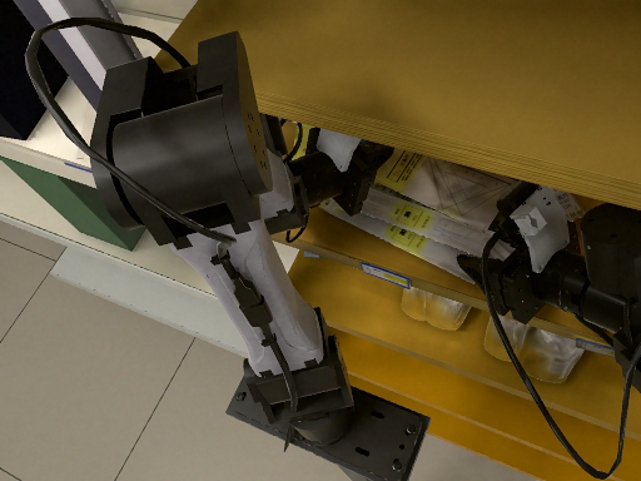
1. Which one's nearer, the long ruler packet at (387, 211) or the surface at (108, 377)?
the long ruler packet at (387, 211)
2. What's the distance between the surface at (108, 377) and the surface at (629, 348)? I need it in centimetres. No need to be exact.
158 cm
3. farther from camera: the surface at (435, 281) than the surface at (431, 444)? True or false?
false
